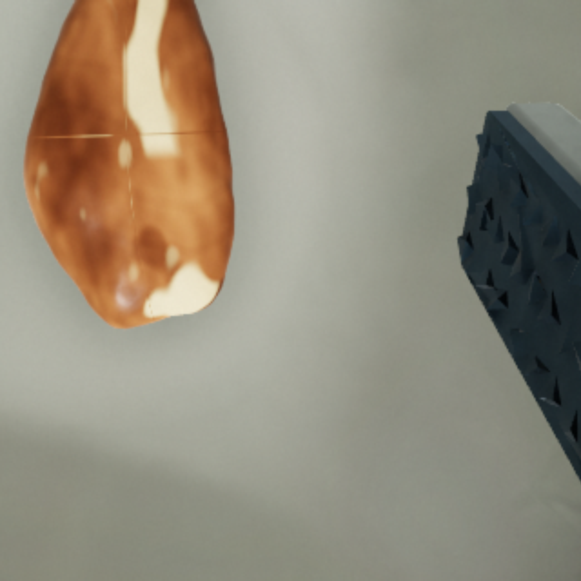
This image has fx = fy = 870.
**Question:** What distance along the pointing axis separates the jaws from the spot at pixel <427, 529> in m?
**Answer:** Around 0.021 m.

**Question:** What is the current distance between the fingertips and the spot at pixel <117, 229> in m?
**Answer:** Around 0.044 m.

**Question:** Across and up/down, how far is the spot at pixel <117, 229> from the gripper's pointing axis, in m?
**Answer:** 0.015 m left, 0.022 m down.

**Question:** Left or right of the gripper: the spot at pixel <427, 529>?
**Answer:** Right.

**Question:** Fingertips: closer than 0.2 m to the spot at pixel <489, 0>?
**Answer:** Yes.

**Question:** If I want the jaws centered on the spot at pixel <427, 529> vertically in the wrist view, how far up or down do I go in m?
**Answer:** 0.073 m down.

